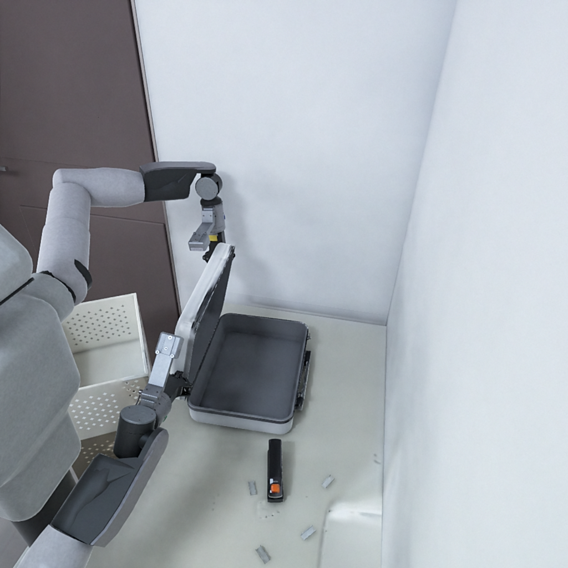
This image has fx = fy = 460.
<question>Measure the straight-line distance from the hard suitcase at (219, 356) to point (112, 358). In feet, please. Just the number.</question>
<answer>1.9</answer>
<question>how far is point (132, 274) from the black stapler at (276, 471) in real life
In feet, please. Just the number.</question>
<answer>4.0</answer>
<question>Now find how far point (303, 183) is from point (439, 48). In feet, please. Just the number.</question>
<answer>1.5</answer>
